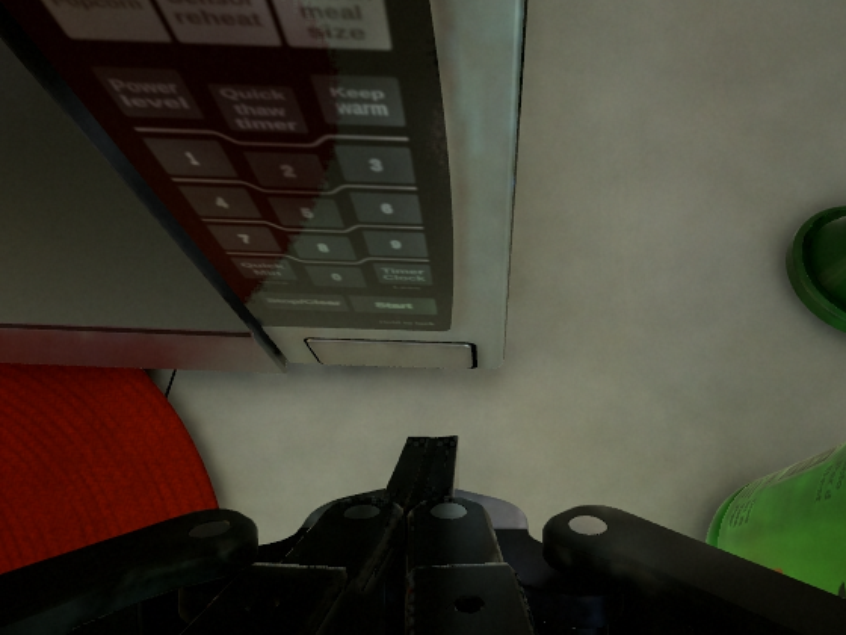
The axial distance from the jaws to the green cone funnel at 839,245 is 15.9 cm.
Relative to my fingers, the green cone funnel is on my right.
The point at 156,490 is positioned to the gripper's left.
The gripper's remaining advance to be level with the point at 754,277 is 18.0 cm.
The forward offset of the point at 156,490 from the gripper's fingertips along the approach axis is 12.7 cm.
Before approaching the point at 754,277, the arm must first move 14.5 cm right and 3.5 cm up.
